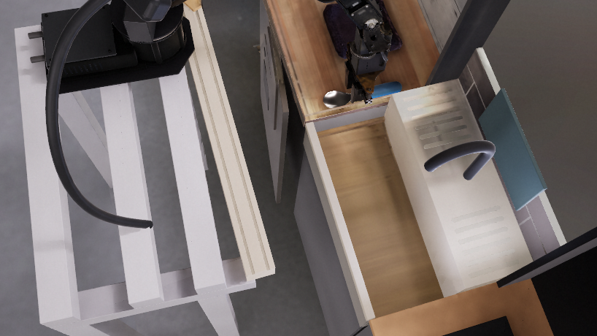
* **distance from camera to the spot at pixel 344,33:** 105.0 cm
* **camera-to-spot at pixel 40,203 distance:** 88.3 cm
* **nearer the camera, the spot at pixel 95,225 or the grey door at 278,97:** the grey door at 278,97
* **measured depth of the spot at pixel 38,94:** 94.1 cm
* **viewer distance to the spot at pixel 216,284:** 85.4 cm
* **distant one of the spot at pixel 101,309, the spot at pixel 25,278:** the spot at pixel 25,278
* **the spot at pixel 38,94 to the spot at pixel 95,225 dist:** 61.4 cm
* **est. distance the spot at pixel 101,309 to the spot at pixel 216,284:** 16.1 cm
